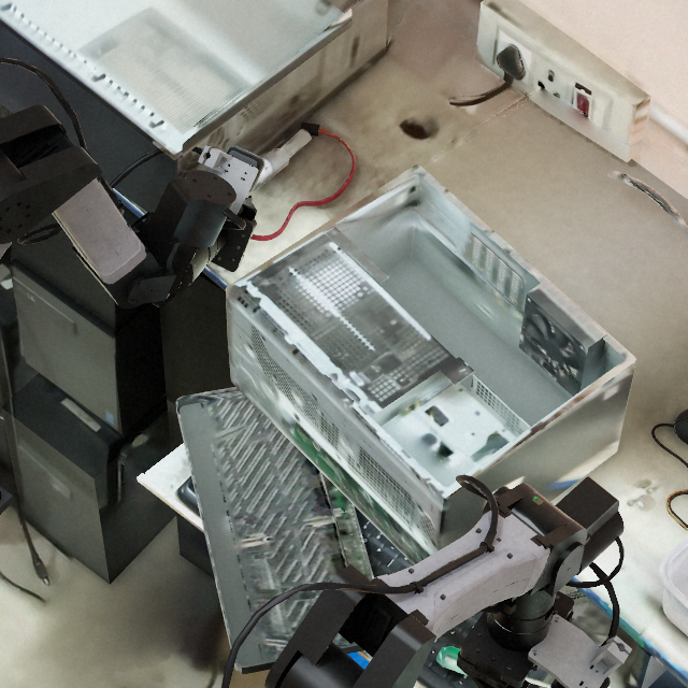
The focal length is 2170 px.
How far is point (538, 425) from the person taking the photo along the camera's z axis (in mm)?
2097

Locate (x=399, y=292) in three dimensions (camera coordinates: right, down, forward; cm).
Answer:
(6.1, -5.6, 237.7)

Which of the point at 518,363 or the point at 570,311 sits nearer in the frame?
the point at 570,311

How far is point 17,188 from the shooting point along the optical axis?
196.4 cm

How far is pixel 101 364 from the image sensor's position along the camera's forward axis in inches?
105.90

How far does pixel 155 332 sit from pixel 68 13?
1.590ft

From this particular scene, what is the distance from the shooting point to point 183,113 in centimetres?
228.8

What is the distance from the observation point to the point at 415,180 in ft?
7.551

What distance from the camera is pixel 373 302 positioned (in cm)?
219.2

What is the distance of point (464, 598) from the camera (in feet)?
5.636

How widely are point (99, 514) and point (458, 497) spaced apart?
0.969m

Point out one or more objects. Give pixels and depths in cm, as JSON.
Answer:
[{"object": "thermal paste syringe", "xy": [294, 144], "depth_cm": 249.2}, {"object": "red cable", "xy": [309, 127], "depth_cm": 252.3}]

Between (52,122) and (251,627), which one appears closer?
(251,627)

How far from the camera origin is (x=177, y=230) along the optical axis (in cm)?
221.1

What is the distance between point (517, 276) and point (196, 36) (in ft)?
1.460

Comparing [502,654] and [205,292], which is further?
[205,292]

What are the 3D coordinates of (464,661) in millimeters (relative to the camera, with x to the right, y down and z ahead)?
(109, 287, 1963)

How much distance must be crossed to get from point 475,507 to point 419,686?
8.44 inches
